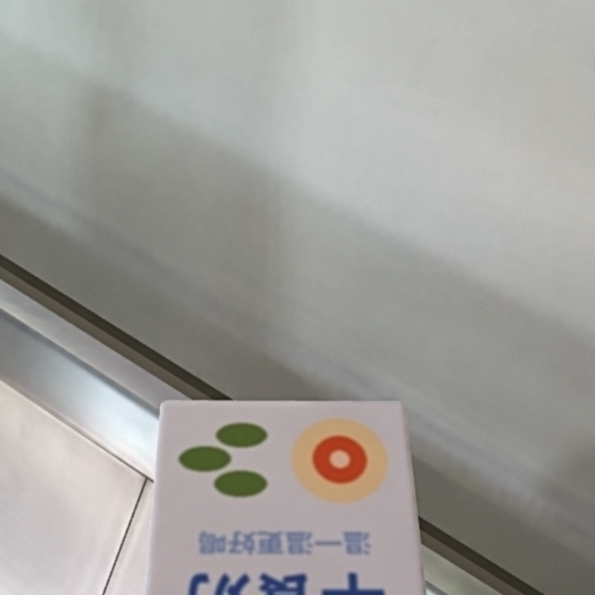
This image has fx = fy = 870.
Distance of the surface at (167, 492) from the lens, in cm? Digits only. 20.1
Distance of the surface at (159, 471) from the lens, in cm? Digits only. 20.5
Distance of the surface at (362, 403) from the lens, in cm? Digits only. 21.9
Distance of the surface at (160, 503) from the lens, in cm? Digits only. 19.9
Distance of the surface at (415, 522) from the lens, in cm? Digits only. 19.9
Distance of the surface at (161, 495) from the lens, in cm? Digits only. 20.1
